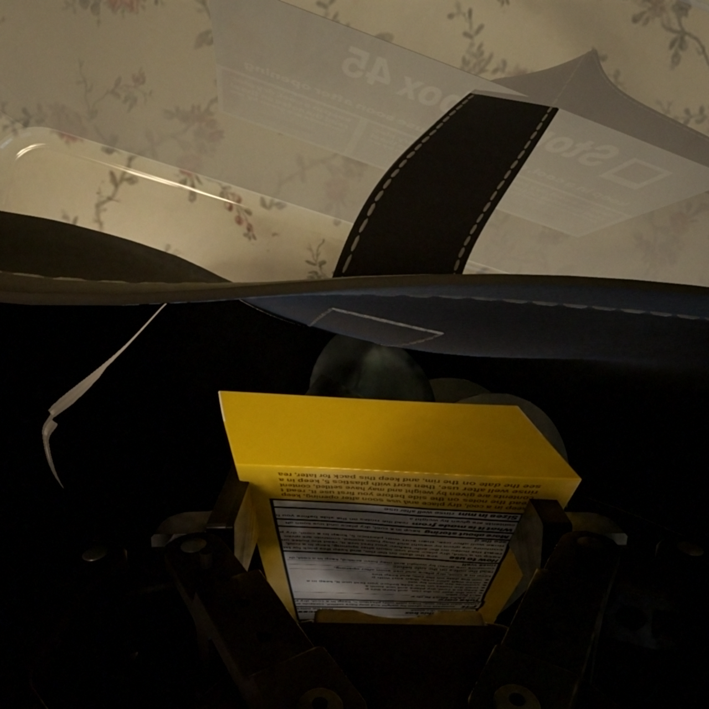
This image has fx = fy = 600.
Of the surface at [653, 510] and the surface at [55, 607], nearest the camera position is the surface at [55, 607].
Straight-line distance, the surface at [244, 501] to the surface at [477, 468]: 5.8 centimetres.
The surface at [442, 176] appears at a camera distance of 14.9 centimetres.
The depth of the surface at [477, 468] is 14.3 centimetres.
The surface at [352, 700] is at a depth of 8.0 centimetres.
